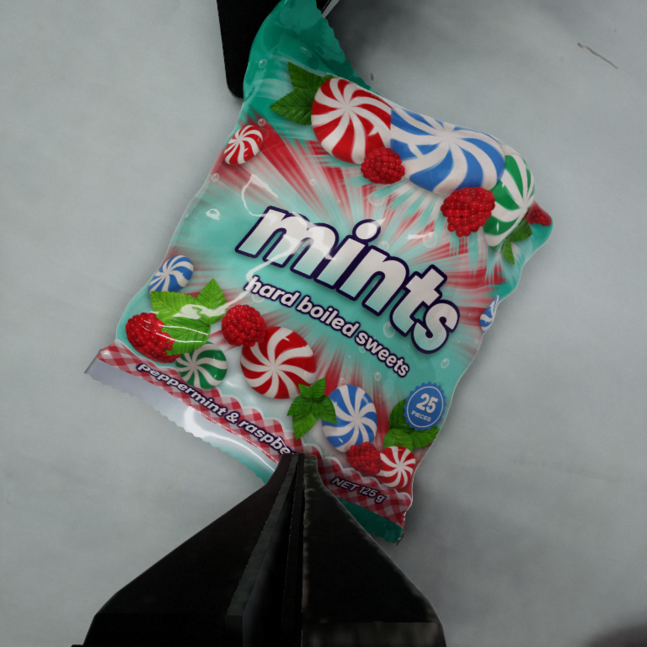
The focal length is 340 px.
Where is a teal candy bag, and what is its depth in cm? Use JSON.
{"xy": [328, 287], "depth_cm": 11.9}
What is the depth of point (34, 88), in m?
0.126
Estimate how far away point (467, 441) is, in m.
0.150
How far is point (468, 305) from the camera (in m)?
0.128
